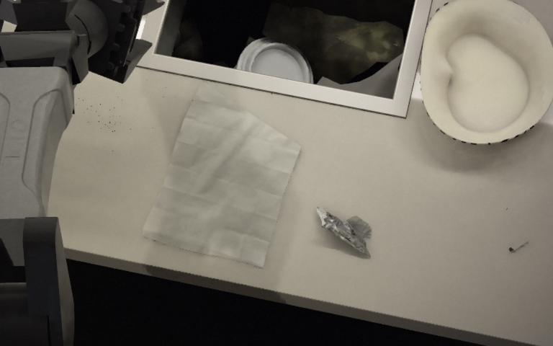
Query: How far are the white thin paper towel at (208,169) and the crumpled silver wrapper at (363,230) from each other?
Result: 0.17 m
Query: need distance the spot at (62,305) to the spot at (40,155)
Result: 0.13 m
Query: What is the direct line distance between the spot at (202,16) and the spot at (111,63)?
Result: 0.48 m
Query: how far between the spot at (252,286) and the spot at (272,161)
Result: 0.13 m
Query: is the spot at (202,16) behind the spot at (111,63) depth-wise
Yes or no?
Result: yes
